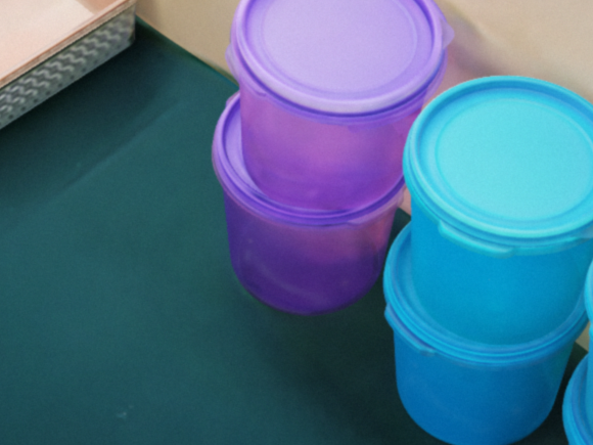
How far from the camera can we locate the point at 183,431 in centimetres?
241.7

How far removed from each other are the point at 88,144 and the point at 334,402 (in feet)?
1.512

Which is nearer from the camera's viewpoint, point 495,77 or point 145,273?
point 495,77

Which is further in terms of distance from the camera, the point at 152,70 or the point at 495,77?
the point at 152,70

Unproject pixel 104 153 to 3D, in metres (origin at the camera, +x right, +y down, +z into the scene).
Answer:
(-0.221, -0.079, 2.670)

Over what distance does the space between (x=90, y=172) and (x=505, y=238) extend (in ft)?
2.255

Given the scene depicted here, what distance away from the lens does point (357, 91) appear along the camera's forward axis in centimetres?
223.2

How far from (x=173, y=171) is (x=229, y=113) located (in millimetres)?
234

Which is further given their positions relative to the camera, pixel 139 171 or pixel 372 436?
pixel 139 171

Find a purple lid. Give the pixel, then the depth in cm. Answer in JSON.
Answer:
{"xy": [324, 74], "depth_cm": 224.5}

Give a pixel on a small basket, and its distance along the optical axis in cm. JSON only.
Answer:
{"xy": [43, 83], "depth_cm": 269.6}

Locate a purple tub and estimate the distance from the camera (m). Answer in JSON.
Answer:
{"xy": [301, 176], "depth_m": 2.317}

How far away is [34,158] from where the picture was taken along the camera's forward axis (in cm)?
266.3

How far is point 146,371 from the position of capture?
2.467 meters

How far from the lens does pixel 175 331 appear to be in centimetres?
250.3

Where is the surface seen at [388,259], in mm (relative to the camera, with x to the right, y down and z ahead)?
(92, 37, 2333)

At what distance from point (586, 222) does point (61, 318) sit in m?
0.656

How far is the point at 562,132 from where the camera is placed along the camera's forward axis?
2209 mm

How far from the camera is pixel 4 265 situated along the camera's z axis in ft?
8.393

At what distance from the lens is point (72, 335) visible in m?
2.497

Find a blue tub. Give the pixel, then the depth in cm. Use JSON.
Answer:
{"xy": [496, 315], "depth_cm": 222.3}
